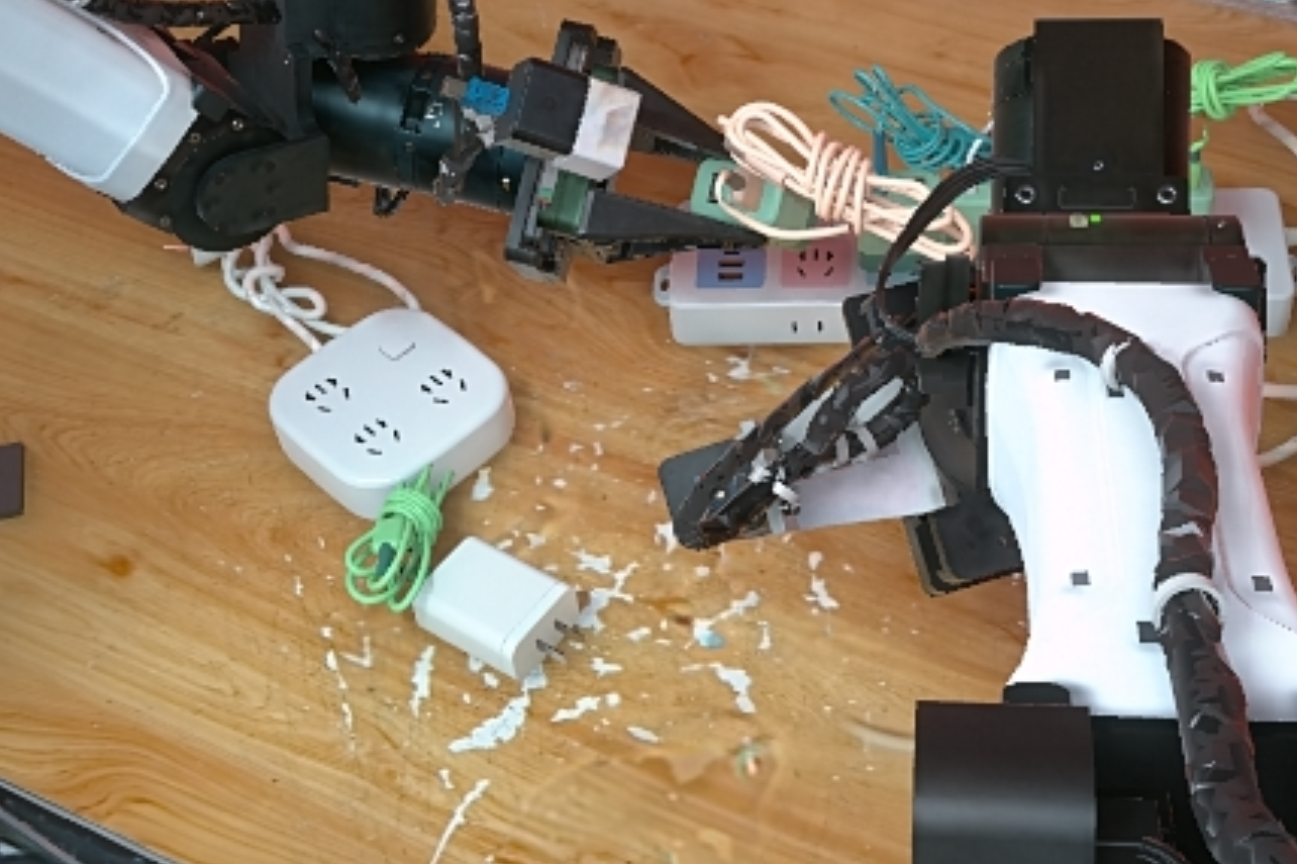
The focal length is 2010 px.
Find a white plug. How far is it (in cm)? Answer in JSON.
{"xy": [516, 632], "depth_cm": 86.5}
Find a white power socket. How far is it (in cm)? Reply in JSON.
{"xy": [425, 383], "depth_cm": 96.0}
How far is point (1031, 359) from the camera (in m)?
0.457
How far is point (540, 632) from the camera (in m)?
0.874
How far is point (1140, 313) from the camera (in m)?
0.467
